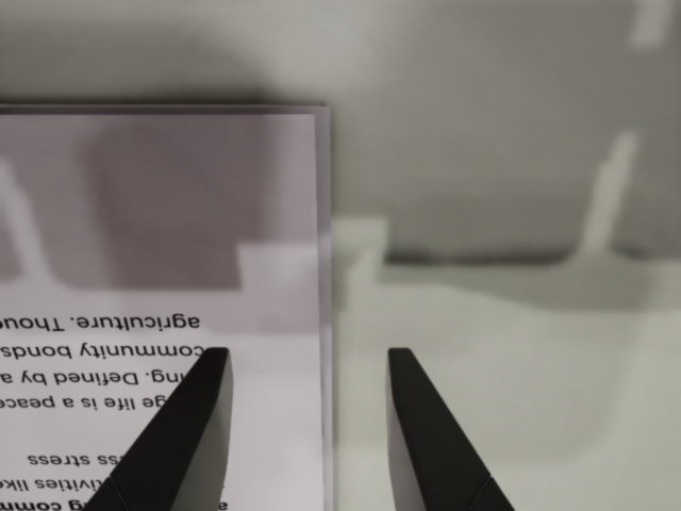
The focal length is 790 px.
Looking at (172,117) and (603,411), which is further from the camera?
(603,411)

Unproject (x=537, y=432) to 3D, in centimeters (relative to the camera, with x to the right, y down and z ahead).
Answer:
(4.9, 4.4, 19.5)

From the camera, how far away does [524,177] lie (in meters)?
0.149

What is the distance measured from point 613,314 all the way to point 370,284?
5.3 cm

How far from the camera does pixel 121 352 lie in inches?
6.71

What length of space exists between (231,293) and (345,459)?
0.216 feet

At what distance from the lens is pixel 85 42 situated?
0.132 meters

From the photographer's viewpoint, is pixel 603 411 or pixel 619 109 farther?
pixel 603 411

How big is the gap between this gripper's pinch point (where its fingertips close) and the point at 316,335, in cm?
2.1

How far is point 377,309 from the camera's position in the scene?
0.170 meters

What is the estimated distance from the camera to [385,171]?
0.148 meters

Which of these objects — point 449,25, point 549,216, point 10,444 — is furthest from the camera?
point 10,444

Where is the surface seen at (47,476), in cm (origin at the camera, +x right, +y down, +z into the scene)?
(-7.3, 5.5, 19.7)

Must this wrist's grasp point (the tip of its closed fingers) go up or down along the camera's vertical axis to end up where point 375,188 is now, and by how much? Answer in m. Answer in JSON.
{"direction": "up", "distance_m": 0.033}

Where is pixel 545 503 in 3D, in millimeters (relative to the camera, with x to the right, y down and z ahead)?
(55, 67, 213)

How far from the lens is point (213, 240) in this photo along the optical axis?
0.151 meters

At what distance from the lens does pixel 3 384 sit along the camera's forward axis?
0.176m

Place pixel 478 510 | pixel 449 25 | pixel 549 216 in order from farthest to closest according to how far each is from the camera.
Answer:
pixel 549 216 > pixel 449 25 > pixel 478 510

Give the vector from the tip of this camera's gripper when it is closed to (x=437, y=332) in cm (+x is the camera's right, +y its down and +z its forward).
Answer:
(2.7, -0.4, 2.8)

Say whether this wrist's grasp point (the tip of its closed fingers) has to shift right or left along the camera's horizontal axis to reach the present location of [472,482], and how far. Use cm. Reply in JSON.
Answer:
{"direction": "right", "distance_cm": 2.4}

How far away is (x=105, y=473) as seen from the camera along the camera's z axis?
7.74 inches

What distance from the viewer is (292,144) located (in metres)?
0.138

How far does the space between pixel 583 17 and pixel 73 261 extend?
0.339ft

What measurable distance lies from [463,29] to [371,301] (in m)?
0.062

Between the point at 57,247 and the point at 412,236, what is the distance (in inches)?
2.72

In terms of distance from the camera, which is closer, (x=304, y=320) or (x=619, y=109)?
(x=619, y=109)

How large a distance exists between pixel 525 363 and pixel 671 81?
71 millimetres
